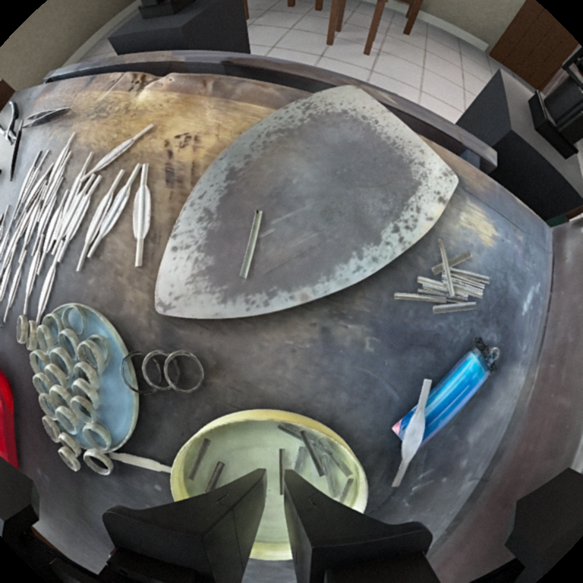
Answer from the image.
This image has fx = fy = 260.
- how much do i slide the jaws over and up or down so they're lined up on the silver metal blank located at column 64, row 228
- 155 millimeters left and 134 millimeters up
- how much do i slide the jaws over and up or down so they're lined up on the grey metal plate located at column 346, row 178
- 37 millimeters right and 149 millimeters up
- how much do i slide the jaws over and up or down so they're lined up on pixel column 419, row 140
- 89 millimeters right and 184 millimeters up
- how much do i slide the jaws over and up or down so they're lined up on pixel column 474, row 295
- 118 millimeters right and 86 millimeters up
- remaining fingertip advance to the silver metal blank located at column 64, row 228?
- Around 21 millimeters
